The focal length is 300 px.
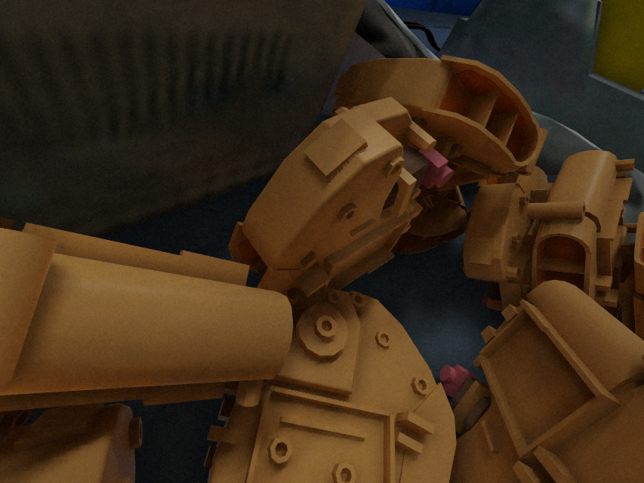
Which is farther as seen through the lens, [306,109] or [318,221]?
[306,109]

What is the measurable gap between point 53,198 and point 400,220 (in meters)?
0.12

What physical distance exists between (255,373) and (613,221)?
146 mm

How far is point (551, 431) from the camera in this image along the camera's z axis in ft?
0.25

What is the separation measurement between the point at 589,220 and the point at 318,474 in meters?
0.13

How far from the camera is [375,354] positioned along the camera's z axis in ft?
0.35

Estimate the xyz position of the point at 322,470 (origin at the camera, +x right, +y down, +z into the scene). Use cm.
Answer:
(0.0, 6.3, 8.3)

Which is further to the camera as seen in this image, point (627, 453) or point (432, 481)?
point (432, 481)

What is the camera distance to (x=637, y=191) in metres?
0.17

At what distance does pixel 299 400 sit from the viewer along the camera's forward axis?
0.09 metres

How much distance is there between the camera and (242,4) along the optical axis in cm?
8.5

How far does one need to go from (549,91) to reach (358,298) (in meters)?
0.24

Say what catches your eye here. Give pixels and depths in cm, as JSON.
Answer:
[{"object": "loose gearbox", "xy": [335, 186], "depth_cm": 7.0}]

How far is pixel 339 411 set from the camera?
0.303ft

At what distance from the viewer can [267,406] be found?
0.08 meters

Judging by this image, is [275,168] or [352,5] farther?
[275,168]

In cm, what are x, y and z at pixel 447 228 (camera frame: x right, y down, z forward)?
(6.4, -0.7, 15.5)

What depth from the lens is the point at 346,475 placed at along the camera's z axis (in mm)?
84
